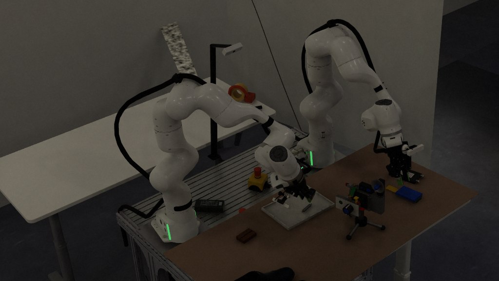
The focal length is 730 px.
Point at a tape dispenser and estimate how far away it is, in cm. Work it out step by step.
Pixel: (234, 95)
Edges: (231, 85), (252, 102)
Size in the image = sqrt((252 - 231)^2 + (102 - 85)^2) = 27 px
True size ≈ 14.1 cm
Depth = focal length * true size / size in the image = 730 * 14.1 / 27 = 381.2 cm
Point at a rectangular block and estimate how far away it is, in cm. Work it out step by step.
Pixel: (412, 197)
Edges: (398, 190), (420, 199)
Size in the image = sqrt((420 - 398)^2 + (199 - 190)^2) = 24 px
True size ≈ 10.0 cm
Depth = focal length * true size / size in the image = 730 * 10.0 / 24 = 304.2 cm
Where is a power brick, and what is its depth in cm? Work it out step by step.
Pixel: (210, 208)
Edges: (194, 205), (224, 206)
Size in the image = sqrt((224 - 194)^2 + (206 - 205)^2) = 30 px
True size ≈ 13.5 cm
Depth = focal length * true size / size in the image = 730 * 13.5 / 30 = 328.5 cm
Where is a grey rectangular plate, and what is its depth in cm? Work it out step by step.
Pixel: (356, 208)
Edges: (335, 197), (364, 209)
Size in the image = sqrt((364 - 335)^2 + (209 - 197)^2) = 31 px
True size ≈ 12.4 cm
Depth = focal length * true size / size in the image = 730 * 12.4 / 31 = 292.0 cm
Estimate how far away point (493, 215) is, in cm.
432.2
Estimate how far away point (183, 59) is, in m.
4.479
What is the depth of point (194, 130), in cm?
372.7
